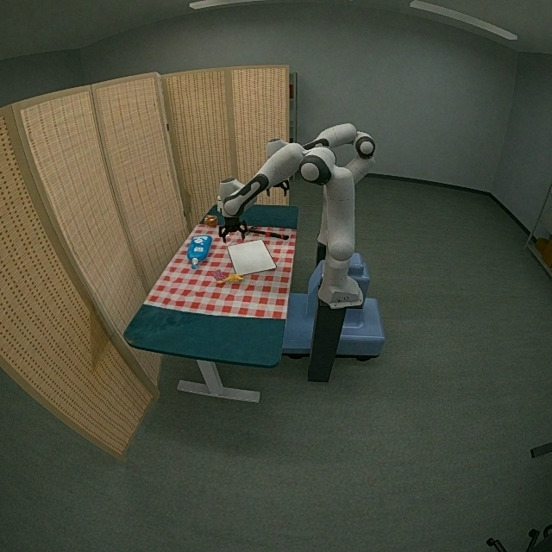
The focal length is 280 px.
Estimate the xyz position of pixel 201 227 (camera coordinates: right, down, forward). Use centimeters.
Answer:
(-51.9, -33.9, 191.7)

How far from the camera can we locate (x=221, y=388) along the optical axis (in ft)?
5.545

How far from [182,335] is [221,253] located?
62.4 cm

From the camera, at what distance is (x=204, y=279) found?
1.484 m

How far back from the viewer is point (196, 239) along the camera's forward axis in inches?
66.20

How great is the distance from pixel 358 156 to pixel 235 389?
1.583 m

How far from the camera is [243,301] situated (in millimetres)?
1357

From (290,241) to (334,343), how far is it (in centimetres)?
67.7

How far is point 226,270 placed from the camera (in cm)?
154.3

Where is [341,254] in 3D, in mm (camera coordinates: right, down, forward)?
(253, -81, 1070)

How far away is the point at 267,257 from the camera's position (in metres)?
1.620

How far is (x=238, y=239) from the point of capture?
1782 millimetres

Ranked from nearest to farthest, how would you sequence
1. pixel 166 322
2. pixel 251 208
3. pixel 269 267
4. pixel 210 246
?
pixel 166 322 → pixel 269 267 → pixel 210 246 → pixel 251 208

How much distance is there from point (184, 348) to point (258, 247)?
785 millimetres

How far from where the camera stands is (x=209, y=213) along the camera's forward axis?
6.811 ft

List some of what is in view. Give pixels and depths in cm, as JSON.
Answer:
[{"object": "whiteboard", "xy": [247, 259], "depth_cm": 161.1}, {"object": "blue pump bottle", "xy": [204, 241], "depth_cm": 165.7}]

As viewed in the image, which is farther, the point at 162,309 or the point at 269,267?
the point at 269,267

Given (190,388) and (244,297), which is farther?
(190,388)
